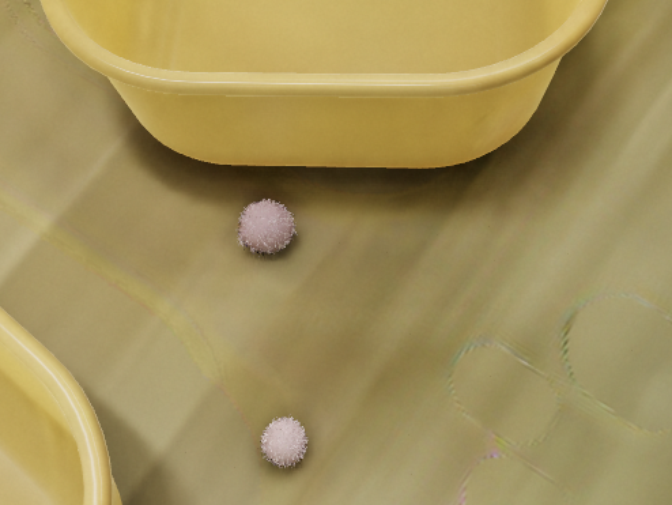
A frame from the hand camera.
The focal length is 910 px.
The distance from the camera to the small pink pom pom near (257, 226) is 284 mm.
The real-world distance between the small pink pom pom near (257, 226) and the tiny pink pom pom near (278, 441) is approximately 68 mm.
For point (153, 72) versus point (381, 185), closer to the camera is point (153, 72).
